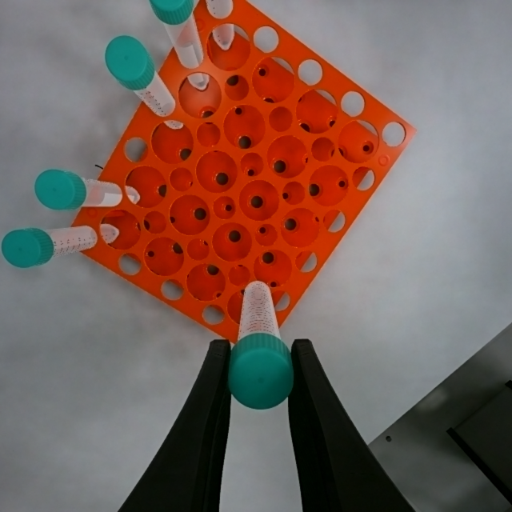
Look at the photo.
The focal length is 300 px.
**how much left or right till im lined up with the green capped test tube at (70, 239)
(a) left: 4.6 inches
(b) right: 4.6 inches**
a

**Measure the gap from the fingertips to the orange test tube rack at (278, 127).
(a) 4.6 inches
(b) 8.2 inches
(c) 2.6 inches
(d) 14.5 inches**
b

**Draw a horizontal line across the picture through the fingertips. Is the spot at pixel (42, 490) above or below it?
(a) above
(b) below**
b

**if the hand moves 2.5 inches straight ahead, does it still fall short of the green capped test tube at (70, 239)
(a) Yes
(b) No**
a

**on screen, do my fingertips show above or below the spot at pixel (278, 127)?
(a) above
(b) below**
b

